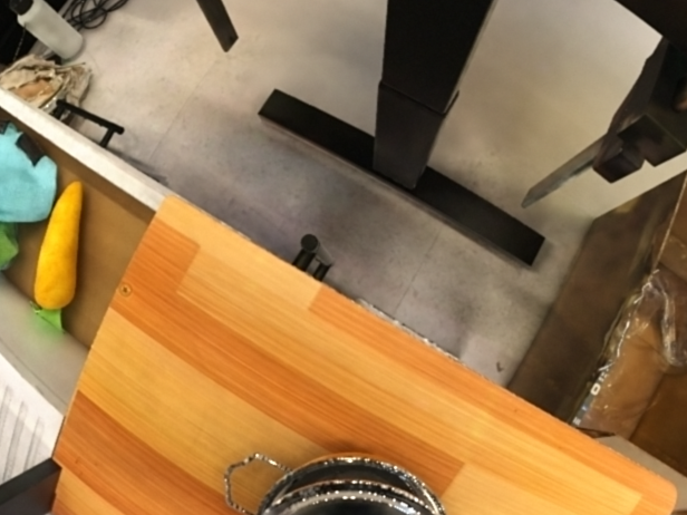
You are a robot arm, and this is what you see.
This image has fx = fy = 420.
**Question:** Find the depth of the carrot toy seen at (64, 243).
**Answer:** From the viewpoint of this photo, the carrot toy seen at (64, 243) is 29.3 centimetres away.

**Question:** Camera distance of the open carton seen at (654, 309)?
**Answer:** Measured from the camera, the open carton seen at (654, 309) is 72.8 centimetres away.

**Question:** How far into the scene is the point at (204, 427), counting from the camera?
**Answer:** The depth of the point at (204, 427) is 21.4 centimetres.

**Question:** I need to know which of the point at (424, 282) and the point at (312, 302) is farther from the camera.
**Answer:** Of the pair the point at (424, 282) and the point at (312, 302), the one farther out is the point at (424, 282).

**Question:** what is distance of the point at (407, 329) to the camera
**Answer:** The point at (407, 329) has a depth from the camera of 32.2 centimetres.

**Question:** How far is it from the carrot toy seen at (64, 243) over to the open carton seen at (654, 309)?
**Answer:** The estimated distance from the open carton seen at (654, 309) to the carrot toy seen at (64, 243) is 100.1 centimetres.

